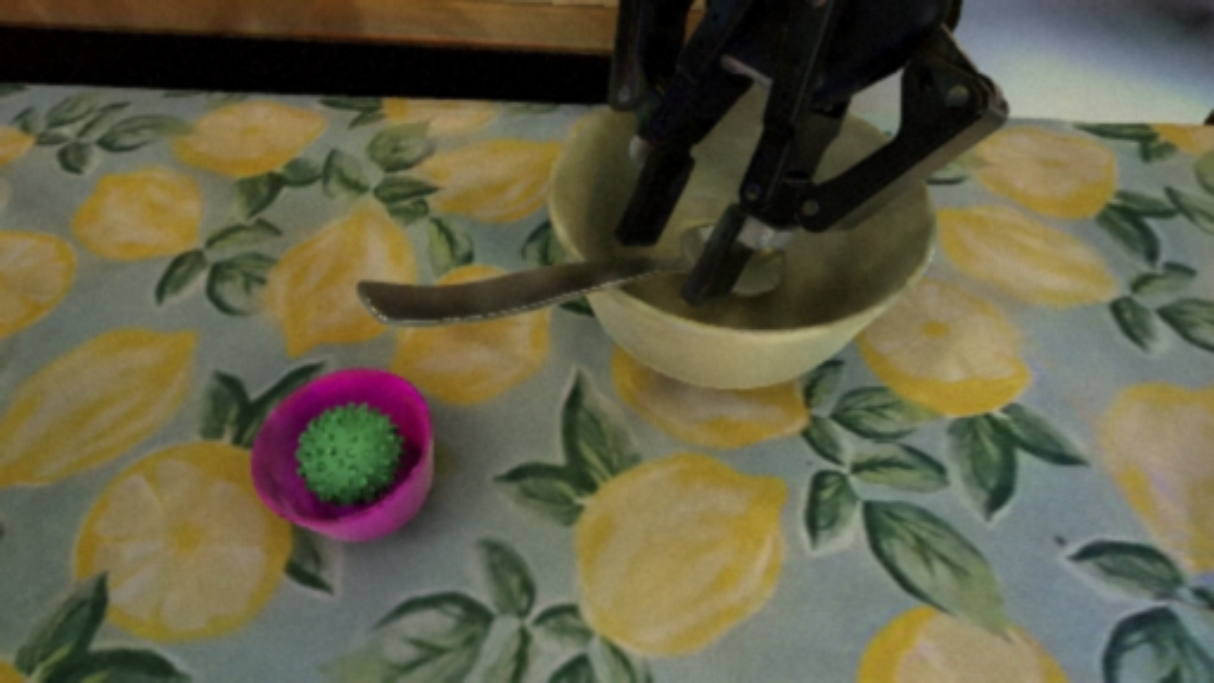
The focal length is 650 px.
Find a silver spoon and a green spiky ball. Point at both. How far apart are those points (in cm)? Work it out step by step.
Silver spoon: at (423, 299), depth: about 16.4 cm
Green spiky ball: at (330, 463), depth: about 21.6 cm
Difference across the image: about 6.9 cm
Depth difference = 21.6 - 16.4 = 5.2 cm
Total distance = sqrt(difference across the image^2 + depth difference^2) = sqrt(6.9^2 + 5.2^2) = 8.6 cm
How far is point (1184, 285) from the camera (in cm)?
30.1
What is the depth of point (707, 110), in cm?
22.8
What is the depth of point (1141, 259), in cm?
31.3
